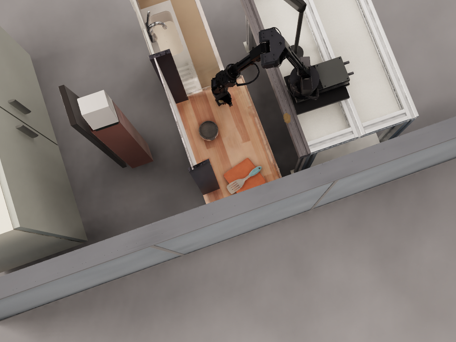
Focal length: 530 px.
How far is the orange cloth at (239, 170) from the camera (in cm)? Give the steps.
Real size ≈ 10.8 cm
Edges: (227, 180), (252, 162)
Size in the image = sqrt((252 - 227)^2 + (180 - 162)^2) = 31 px
Distance = focal length * real size / size in the image = 530 * 10.8 / 31 = 184.6 cm
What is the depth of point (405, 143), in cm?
160.2
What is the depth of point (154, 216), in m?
2.34
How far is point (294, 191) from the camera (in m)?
1.58
